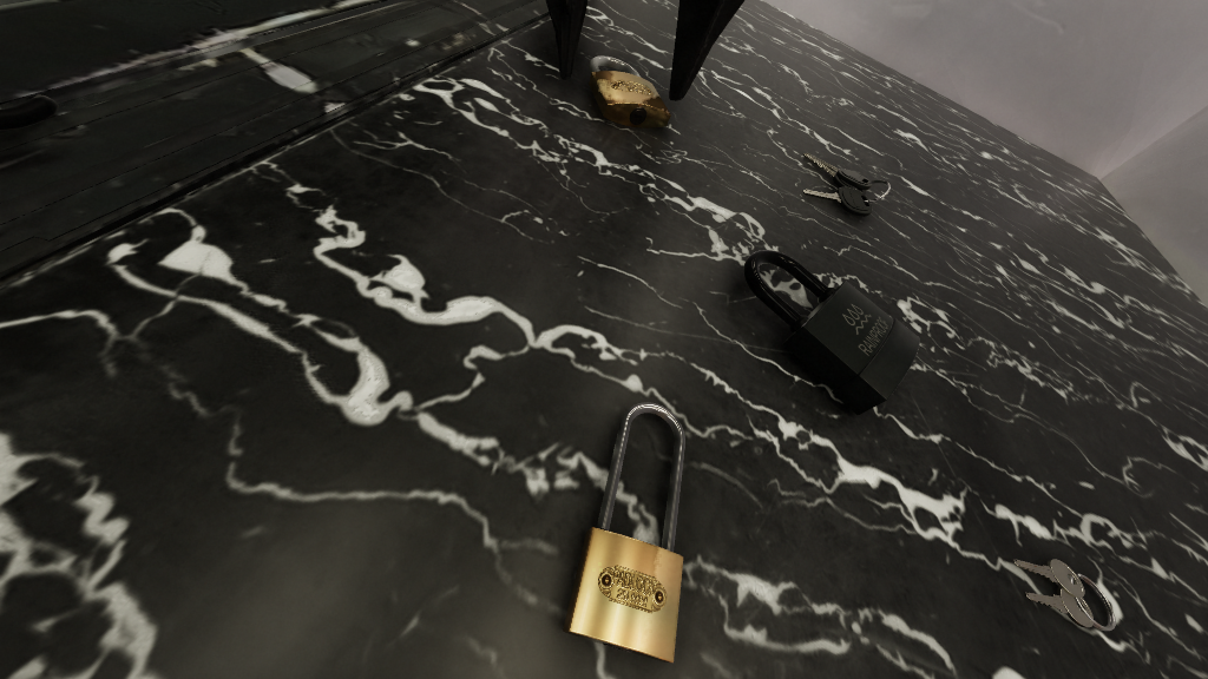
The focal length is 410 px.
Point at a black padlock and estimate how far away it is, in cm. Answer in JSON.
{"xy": [842, 356], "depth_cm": 18.0}
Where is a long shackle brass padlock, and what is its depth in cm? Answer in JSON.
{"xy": [639, 594], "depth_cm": 11.1}
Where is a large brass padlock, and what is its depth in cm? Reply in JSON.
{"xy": [612, 97], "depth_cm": 26.3}
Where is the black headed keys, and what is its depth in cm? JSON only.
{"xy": [848, 199], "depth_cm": 30.1}
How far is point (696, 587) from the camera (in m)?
0.128
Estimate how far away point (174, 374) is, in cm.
11.8
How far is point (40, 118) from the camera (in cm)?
14.7
